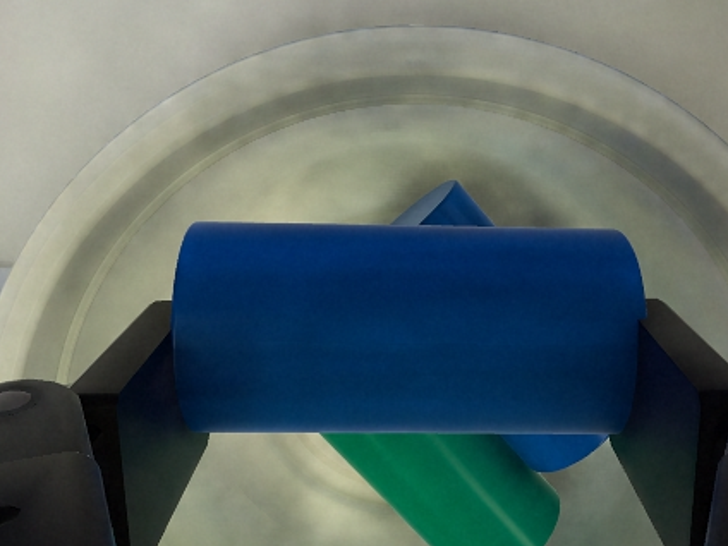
- distance camera to point column 340, row 366: 10.7 cm
- true distance the long blue block at column 359, row 306 to point column 340, row 366: 0.8 cm
- the long blue block at column 359, row 306 depth from viewpoint: 10.7 cm
- point column 507, row 78 depth: 13.1 cm
- point column 138, row 66 z-depth: 19.3 cm
- direct distance point column 299, row 201–point column 287, row 35: 3.7 cm
